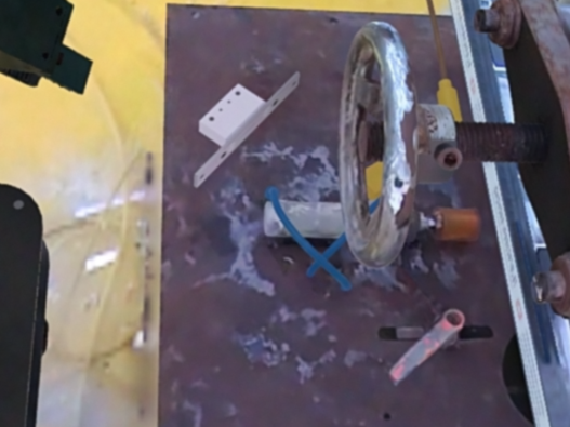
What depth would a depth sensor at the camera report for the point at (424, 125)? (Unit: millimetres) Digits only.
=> 417
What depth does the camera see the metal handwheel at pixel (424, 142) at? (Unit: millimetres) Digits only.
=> 414
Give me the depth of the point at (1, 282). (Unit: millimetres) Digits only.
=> 1159
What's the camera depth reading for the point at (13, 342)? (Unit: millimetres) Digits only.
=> 1127
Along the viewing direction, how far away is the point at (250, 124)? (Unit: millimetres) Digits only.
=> 842
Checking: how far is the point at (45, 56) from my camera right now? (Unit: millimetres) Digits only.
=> 516
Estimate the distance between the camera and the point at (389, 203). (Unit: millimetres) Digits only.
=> 391
